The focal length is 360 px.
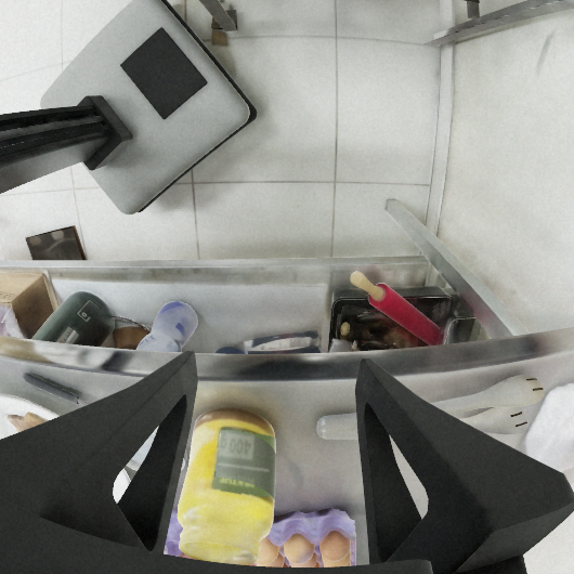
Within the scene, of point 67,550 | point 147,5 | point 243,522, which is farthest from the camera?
point 147,5

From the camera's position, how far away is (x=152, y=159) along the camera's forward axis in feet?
2.802

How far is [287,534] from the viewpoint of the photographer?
1.333 ft

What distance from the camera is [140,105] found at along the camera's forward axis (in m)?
0.783

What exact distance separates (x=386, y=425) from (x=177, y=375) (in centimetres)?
5.5

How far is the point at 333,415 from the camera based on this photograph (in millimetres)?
334

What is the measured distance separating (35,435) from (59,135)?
684mm

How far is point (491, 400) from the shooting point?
0.993ft

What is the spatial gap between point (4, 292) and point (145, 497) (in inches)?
35.84

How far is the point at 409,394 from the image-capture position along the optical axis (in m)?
0.082

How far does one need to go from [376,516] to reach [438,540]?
38 millimetres

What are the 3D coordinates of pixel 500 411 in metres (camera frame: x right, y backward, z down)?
(0.240, -0.343, 0.145)

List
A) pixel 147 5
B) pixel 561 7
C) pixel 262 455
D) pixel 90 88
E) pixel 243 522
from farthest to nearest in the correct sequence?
pixel 90 88 → pixel 147 5 → pixel 561 7 → pixel 262 455 → pixel 243 522

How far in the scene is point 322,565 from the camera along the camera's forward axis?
1.529ft

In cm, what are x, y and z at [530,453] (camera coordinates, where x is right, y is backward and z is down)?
(31.0, -35.7, 22.1)

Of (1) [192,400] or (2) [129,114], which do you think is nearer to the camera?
(1) [192,400]

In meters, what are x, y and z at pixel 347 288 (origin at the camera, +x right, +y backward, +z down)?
(0.135, -0.805, 0.005)

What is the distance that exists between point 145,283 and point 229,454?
61.5 cm

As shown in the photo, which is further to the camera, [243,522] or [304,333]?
[304,333]

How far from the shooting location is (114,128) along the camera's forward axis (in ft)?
2.430

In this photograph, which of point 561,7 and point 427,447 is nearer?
point 427,447

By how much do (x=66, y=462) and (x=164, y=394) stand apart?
0.125ft

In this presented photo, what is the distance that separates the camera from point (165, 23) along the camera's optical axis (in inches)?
26.88
